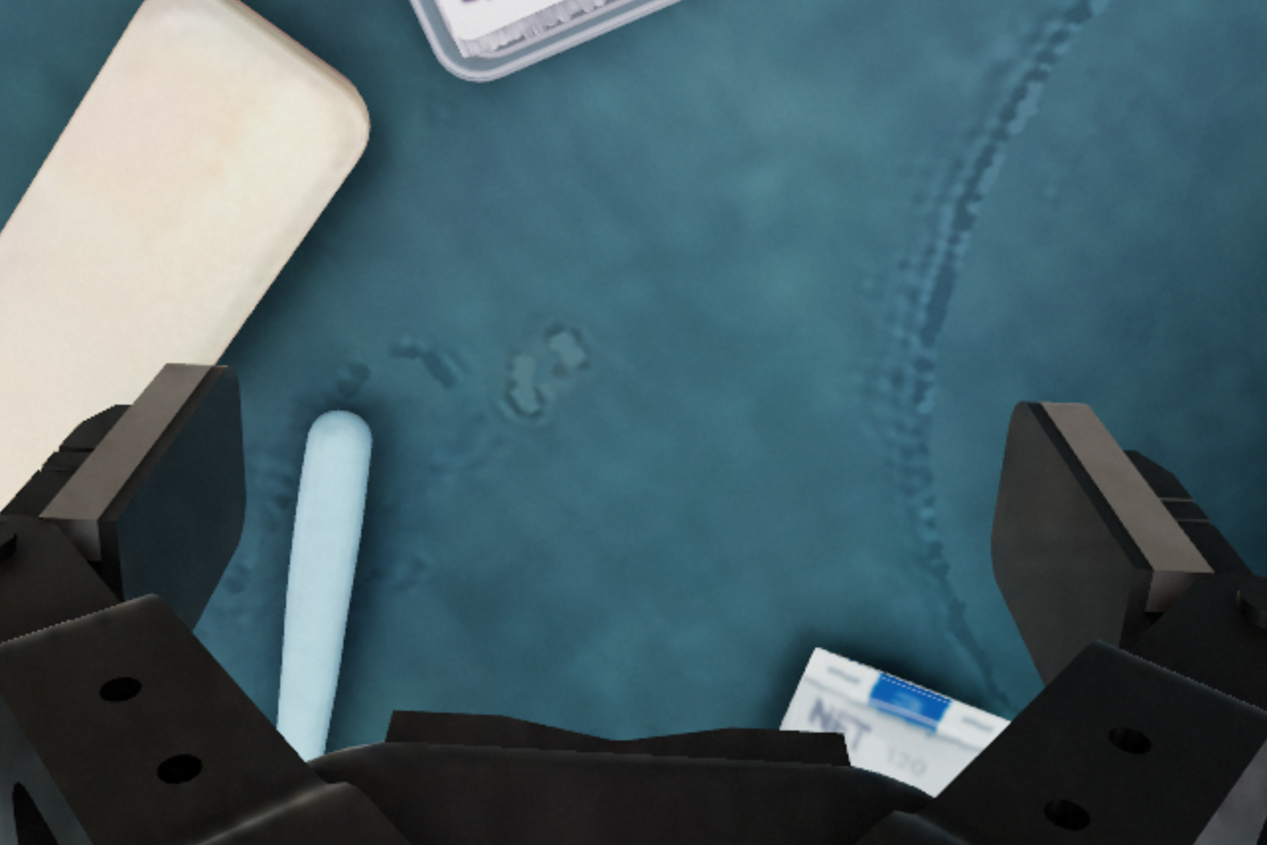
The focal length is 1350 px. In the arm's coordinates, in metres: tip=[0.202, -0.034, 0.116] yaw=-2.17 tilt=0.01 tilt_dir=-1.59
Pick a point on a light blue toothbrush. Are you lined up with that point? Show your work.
Light blue toothbrush: pixel (312, 545)
Going straight down, the gripper lands at: (620, 142)
Offset right in the picture ≈ -0.070 m
Offset up in the picture ≈ -0.098 m
Picture right, in the arm's axes = (cos(yaw), sin(yaw)) = (cos(-2.17), sin(-2.17)) = (-0.564, -0.826)
Picture up, in the arm's axes = (-sin(yaw), cos(yaw)) = (0.826, -0.564)
Move = offset right × picture right + offset up × picture up = -0.070 × (-0.564, -0.826) + (-0.098) × (0.826, -0.564) = (-0.041, 0.113) m
Goal = tip + move = (0.202, -0.034) + (-0.041, 0.113) = (0.161, 0.079) m
Length of the move = √((-0.041)² + 0.113²) = 0.120 m
Lined up (within 0.02 m)? 0.120 ≥ 0.02, so no
